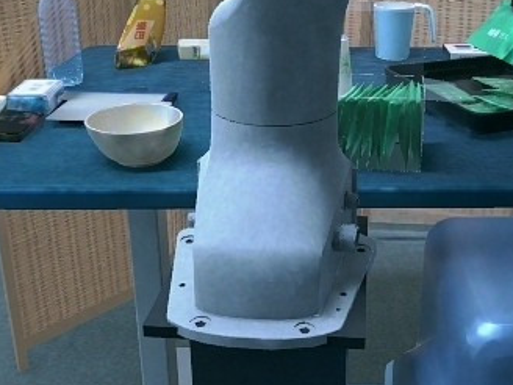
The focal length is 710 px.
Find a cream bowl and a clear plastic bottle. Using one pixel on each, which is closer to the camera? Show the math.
Cream bowl: pixel (155, 132), depth ≈ 82.8 cm
Clear plastic bottle: pixel (68, 71), depth ≈ 116.0 cm
Comparison: 82.8 < 116.0
Answer: cream bowl
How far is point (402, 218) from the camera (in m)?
2.202
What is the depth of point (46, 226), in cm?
157.3
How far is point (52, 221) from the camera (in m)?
1.581
